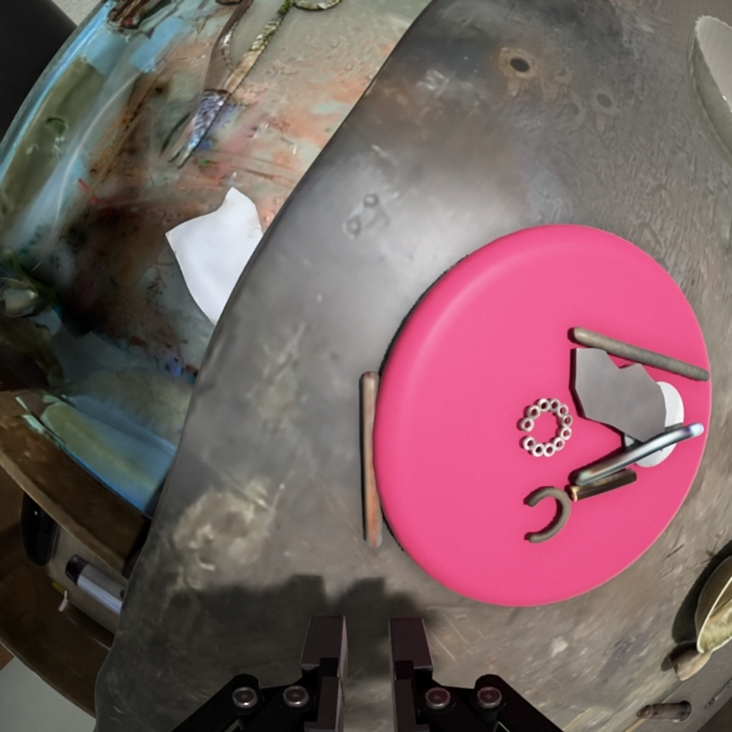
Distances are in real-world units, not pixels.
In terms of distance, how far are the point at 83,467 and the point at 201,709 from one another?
155 millimetres

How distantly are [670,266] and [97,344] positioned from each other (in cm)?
28.2

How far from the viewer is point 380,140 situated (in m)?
0.096

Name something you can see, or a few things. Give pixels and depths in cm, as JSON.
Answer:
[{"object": "small rod", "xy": [370, 505], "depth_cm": 9.9}, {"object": "scissors", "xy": [225, 81], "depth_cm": 17.4}, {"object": "thin rod", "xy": [666, 360], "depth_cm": 8.8}]

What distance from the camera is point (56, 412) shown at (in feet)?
0.484

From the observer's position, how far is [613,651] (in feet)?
0.371

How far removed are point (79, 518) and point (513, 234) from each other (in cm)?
20.9

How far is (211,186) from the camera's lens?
18.5cm

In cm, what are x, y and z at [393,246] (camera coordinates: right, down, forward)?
(0.8, -3.3, 9.9)

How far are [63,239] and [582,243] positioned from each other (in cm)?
28.8

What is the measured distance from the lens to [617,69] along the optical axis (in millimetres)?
92

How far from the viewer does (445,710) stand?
4.7 centimetres

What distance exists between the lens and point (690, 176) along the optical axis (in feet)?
0.313

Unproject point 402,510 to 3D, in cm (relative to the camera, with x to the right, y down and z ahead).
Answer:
(1.0, 3.9, 9.5)

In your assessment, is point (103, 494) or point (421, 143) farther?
point (103, 494)

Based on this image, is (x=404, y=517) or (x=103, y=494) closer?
(x=404, y=517)

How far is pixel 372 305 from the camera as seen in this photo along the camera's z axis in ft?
0.330

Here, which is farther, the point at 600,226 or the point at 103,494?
the point at 103,494
